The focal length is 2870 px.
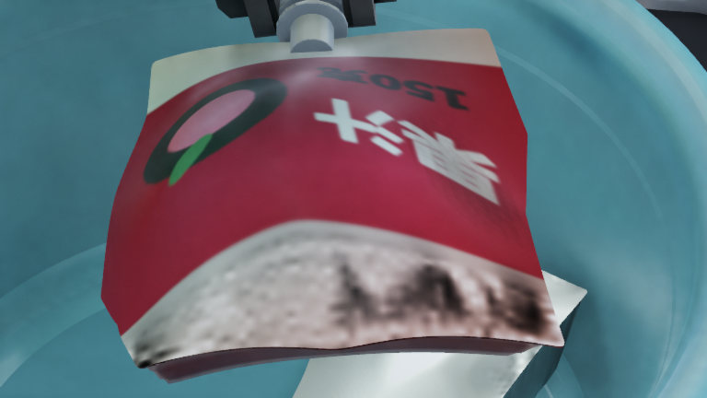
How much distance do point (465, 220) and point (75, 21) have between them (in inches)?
7.21

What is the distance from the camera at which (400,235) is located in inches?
22.37

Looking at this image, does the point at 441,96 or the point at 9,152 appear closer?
the point at 441,96

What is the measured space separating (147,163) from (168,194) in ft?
0.071

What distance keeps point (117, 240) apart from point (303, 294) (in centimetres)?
5.1

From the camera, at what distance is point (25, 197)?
738 millimetres

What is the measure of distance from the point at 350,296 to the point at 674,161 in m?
0.129

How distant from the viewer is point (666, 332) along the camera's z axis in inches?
25.32

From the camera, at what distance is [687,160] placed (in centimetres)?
65.3

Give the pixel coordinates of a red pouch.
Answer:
[216, 204]

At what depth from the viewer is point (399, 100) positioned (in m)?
0.608

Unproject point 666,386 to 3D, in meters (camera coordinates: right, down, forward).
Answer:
(0.065, 0.039, 0.598)

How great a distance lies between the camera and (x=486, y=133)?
0.607m

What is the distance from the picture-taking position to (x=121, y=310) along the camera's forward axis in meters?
0.575

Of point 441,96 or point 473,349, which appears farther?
point 441,96

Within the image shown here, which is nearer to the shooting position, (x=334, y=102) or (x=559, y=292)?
(x=334, y=102)

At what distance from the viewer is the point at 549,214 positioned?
714mm

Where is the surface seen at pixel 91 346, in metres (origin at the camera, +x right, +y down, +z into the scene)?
(-0.067, 0.038, 0.735)
